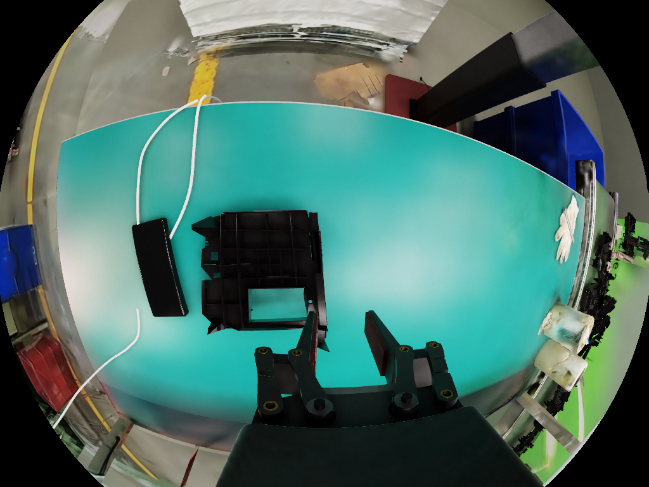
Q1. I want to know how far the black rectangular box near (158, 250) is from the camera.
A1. Measured from the camera, the black rectangular box near (158, 250) is 27.9 cm away.

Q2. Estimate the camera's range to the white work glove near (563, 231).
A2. Along the camera's viewing axis, the white work glove near (563, 231) is 37.7 cm out.

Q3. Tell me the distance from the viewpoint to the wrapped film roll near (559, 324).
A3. From the viewpoint of this photo, the wrapped film roll near (559, 324) is 37.9 cm away.

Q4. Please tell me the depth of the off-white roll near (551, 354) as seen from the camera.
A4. Seen from the camera, the off-white roll near (551, 354) lies at a depth of 41.6 cm.

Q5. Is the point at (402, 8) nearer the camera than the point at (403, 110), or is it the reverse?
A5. In this photo, of the point at (402, 8) and the point at (403, 110), the one closer to the camera is the point at (402, 8).

